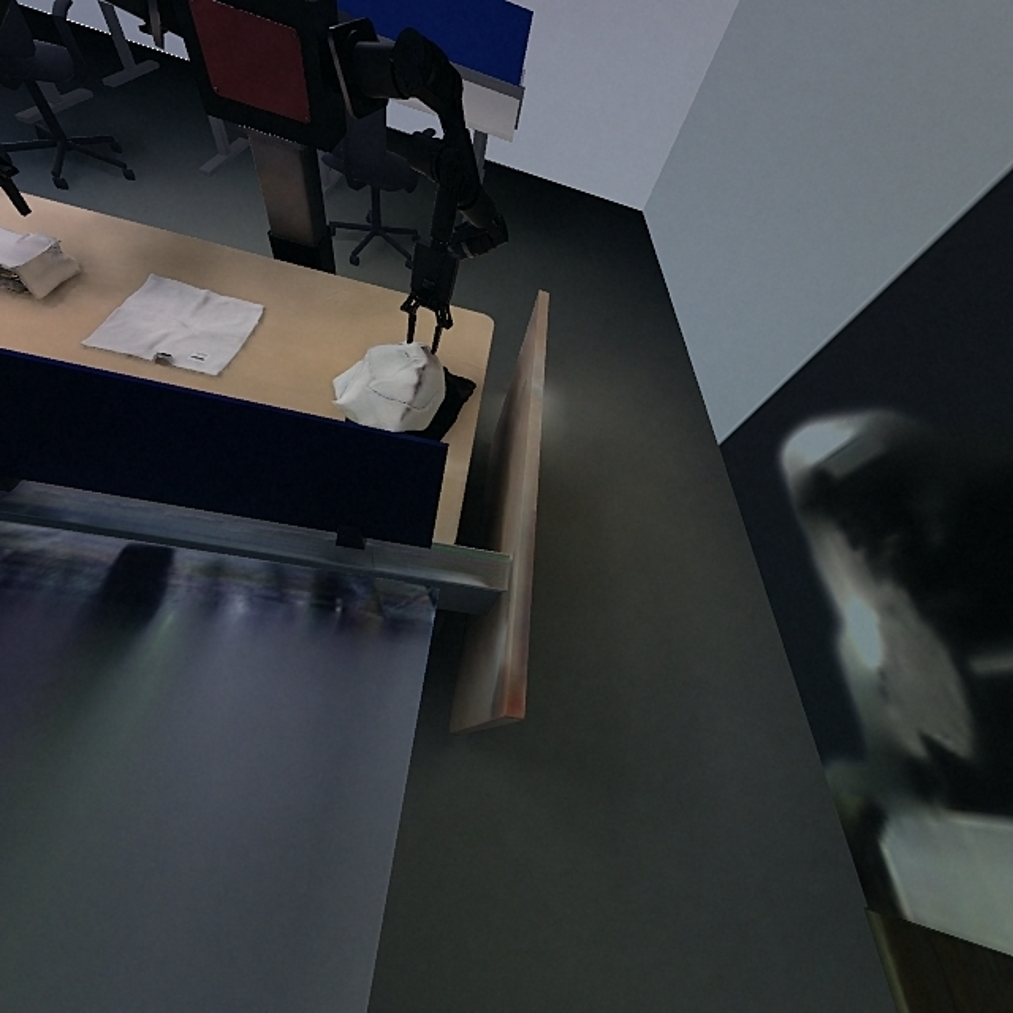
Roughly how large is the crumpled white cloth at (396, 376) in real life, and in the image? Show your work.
True span ~ 17.2 cm
Opposite edges: (370, 376), (441, 376)
Span in pixels = 441 - 370 = 71 px
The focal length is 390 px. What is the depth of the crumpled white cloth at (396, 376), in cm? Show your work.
Depth = focal length * true span / span in pixels = 390 * 17.2 / 71 = 94.5 cm
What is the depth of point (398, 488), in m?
0.612
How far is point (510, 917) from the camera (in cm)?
114.2
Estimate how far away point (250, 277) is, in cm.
118.6
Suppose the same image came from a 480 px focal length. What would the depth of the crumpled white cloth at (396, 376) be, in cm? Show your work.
Depth = focal length * true span / span in pixels = 480 * 17.2 / 71 = 116.3 cm
